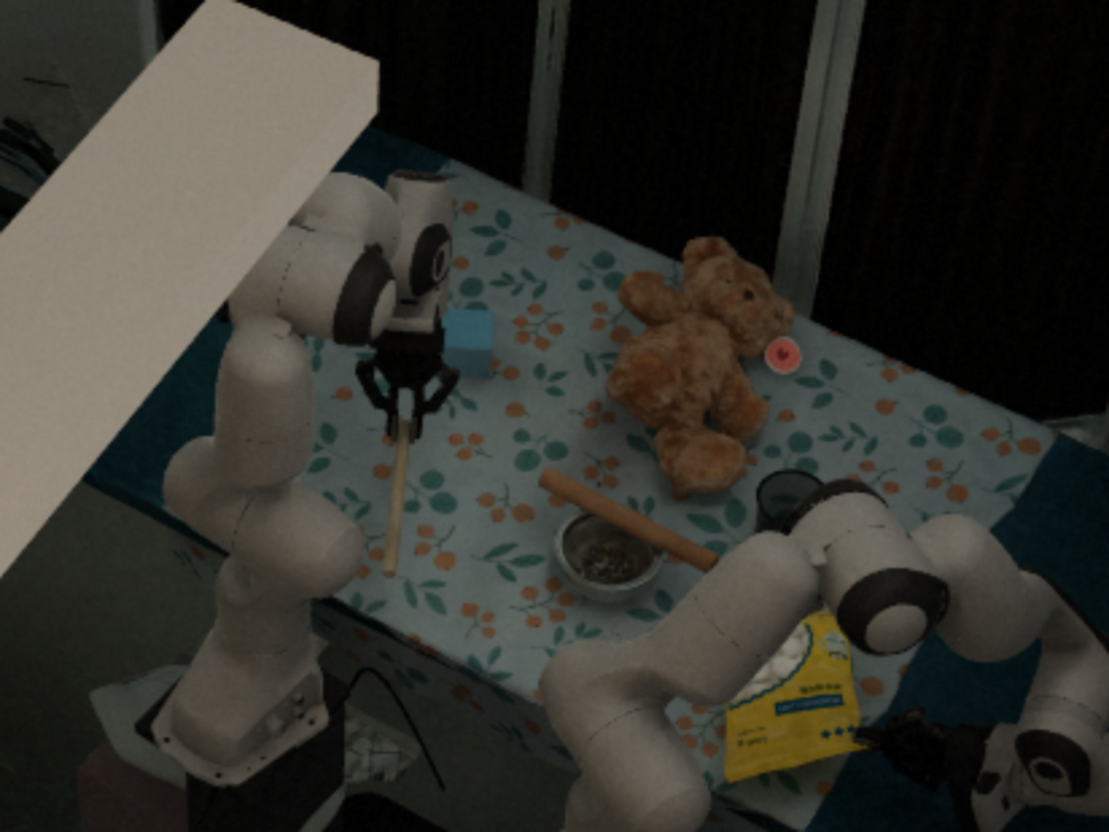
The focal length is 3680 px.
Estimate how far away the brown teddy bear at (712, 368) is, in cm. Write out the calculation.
Real size ≈ 25.7 cm
Opposite edges: (642, 269), (758, 433)
Size in pixels = sqrt((758 - 642)^2 + (433 - 269)^2) = 201 px
Depth = focal length * real size / size in pixels = 3680 * 25.7 / 201 = 470.5 cm
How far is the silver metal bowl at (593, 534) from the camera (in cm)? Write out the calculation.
Real size ≈ 12.8 cm
Opposite edges: (554, 538), (646, 584)
Size in pixels = sqrt((646 - 554)^2 + (584 - 538)^2) = 103 px
Depth = focal length * real size / size in pixels = 3680 * 12.8 / 103 = 457.3 cm
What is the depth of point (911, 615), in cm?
381.2
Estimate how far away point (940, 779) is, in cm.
429.9
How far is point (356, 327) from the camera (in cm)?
395.4
